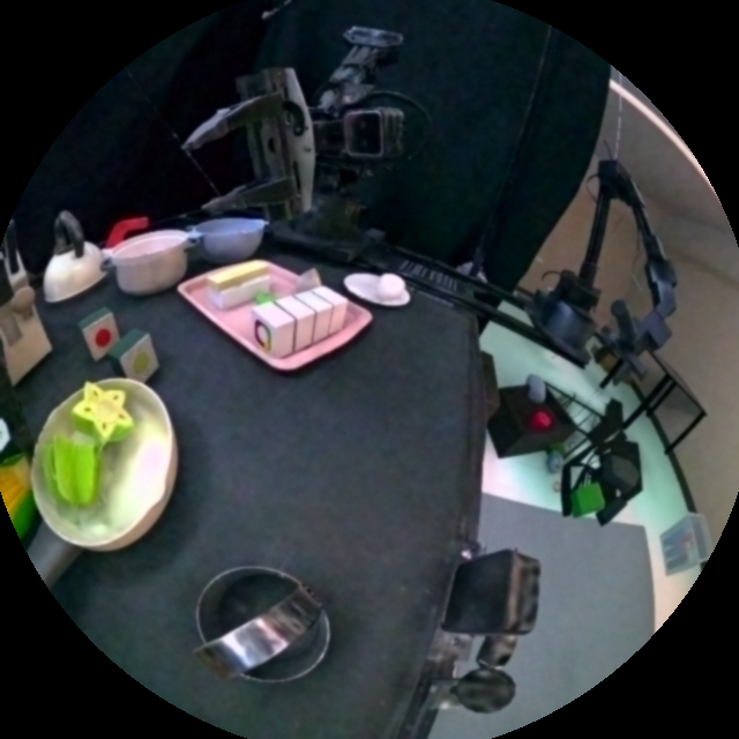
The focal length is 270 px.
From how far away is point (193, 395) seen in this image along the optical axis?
0.18m

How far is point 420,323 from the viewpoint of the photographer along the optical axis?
0.35 meters

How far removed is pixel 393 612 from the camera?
104 millimetres

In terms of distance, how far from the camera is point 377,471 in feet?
0.57

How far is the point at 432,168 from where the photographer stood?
0.47 m

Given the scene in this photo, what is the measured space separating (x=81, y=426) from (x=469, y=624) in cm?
24.5

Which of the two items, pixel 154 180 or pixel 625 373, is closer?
pixel 625 373

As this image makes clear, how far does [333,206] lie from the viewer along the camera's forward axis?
39.1 cm

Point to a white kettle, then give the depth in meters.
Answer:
[86,268], 0.202 meters

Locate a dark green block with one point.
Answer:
(126, 358)

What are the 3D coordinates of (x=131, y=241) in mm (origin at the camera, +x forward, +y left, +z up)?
(248, 347, 186)

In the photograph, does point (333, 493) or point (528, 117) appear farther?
point (528, 117)

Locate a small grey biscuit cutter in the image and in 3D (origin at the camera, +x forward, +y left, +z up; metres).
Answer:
(293, 617), at (0.054, 0.023, -0.075)

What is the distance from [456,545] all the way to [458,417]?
0.12 m

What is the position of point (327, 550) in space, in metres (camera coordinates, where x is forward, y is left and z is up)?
(0.127, 0.024, -0.102)

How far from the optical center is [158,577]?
0.08 metres

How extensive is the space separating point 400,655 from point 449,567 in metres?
0.06

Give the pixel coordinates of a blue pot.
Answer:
(230,244)

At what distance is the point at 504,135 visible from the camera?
361 millimetres

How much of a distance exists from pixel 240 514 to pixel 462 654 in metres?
0.16

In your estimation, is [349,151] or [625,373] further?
[625,373]
